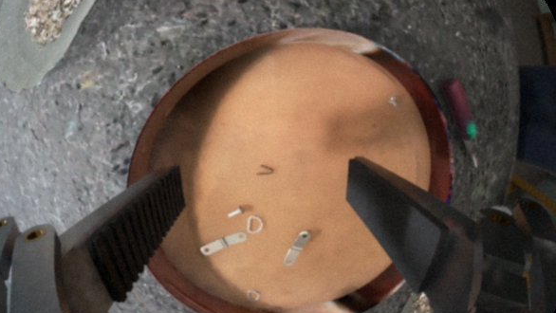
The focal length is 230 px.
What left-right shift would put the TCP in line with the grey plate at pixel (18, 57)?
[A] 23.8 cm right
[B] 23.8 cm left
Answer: [B] 23.8 cm left
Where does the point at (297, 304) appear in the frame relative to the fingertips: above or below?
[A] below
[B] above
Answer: [A] below
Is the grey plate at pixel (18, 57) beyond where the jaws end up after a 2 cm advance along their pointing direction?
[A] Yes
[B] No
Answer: [A] Yes
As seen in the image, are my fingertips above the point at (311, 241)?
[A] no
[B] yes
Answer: [B] yes
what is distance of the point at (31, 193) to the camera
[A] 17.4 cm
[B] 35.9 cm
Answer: [A] 17.4 cm
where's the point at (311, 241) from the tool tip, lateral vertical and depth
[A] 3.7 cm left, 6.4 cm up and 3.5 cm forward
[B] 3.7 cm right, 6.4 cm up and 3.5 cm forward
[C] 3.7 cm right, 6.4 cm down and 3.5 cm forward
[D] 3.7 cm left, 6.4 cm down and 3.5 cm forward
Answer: [C] 3.7 cm right, 6.4 cm down and 3.5 cm forward
